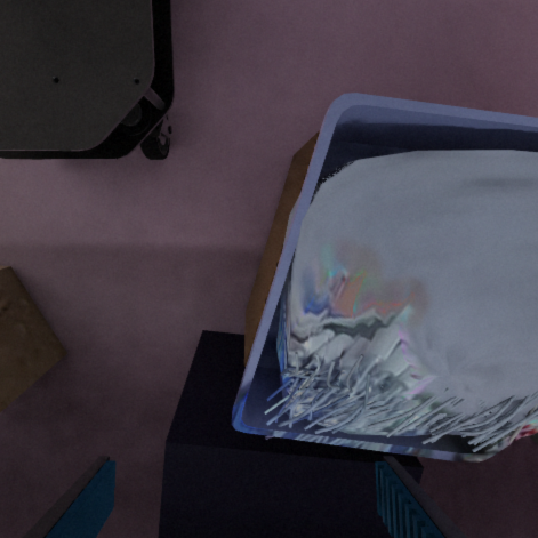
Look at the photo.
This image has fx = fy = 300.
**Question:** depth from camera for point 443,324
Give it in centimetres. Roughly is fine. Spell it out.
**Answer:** Forty-four centimetres.

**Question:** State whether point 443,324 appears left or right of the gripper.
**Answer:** Right.

